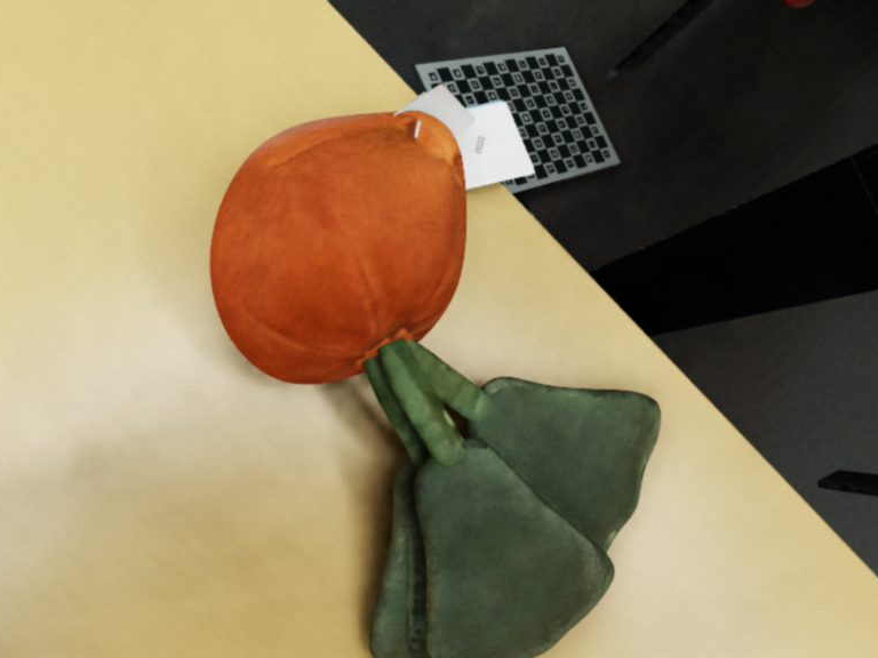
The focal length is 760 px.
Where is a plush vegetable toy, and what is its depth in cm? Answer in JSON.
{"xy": [336, 209], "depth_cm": 20.0}
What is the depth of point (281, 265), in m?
0.202
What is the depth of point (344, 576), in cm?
26.1
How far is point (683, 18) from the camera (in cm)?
37.3
